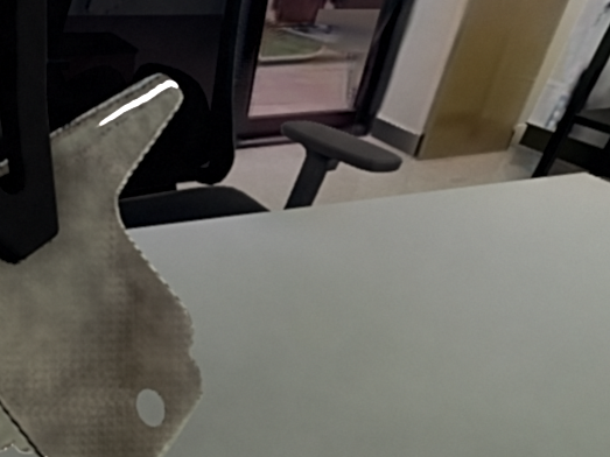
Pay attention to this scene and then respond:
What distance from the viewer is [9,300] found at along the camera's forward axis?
0.095 metres

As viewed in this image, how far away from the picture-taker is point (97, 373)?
0.107 m

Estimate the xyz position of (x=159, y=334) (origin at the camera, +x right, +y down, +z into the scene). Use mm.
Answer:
(-41, 28, 126)

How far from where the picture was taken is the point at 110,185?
129 millimetres

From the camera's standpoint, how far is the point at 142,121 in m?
0.149

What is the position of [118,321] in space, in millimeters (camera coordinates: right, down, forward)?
(-49, 24, 117)

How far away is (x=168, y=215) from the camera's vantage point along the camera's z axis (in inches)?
36.91

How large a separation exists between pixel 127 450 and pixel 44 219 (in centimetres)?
5.8

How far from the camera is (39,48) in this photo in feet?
0.325

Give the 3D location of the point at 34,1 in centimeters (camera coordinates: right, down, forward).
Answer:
(-6.1, -5.1, 9.6)

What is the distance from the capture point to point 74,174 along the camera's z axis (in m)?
0.121

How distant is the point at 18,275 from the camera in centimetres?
9.9

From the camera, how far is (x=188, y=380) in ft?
0.420

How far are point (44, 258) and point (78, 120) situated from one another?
0.156 feet
